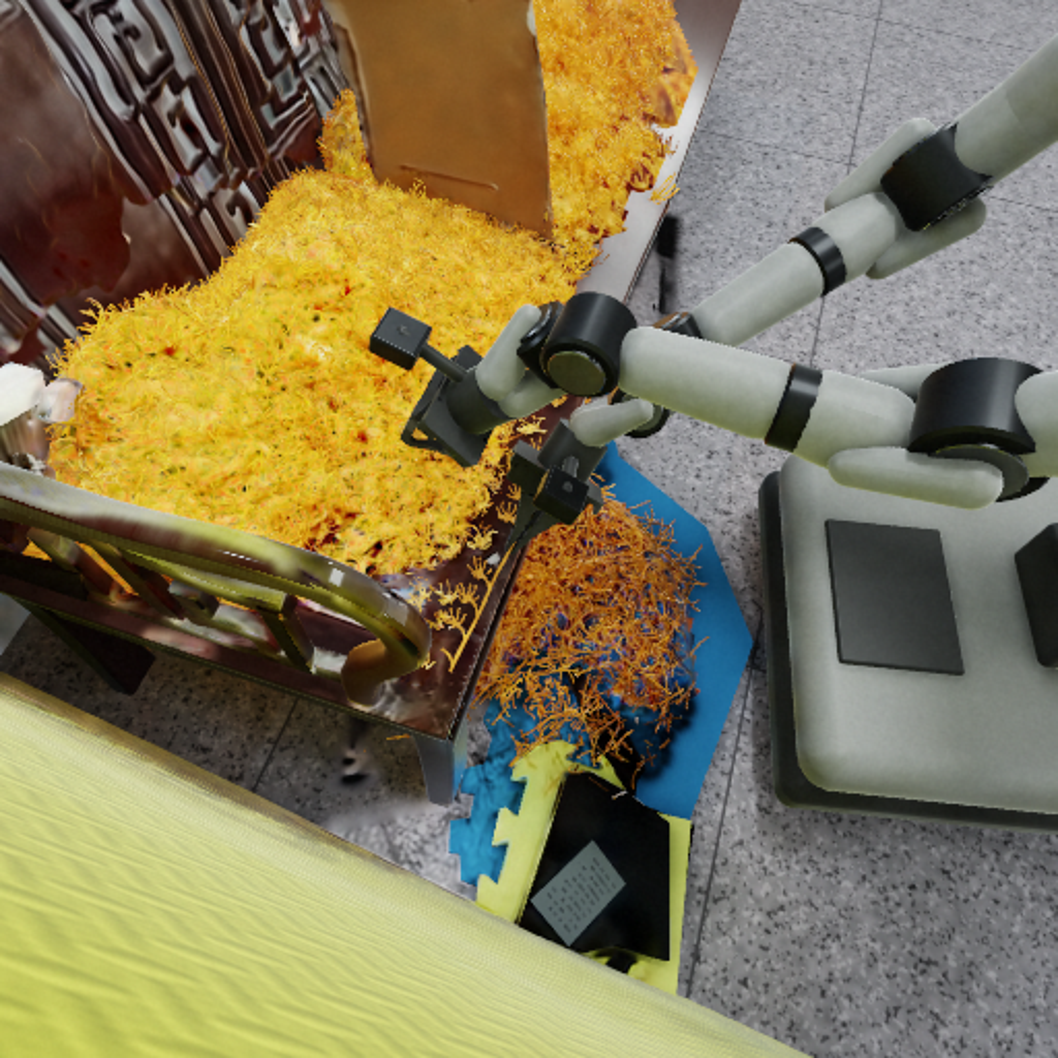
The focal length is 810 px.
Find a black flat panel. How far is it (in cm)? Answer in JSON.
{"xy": [612, 854], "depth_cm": 98.3}
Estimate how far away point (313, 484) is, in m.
0.81
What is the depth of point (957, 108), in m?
1.86
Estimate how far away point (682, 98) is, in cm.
125.7
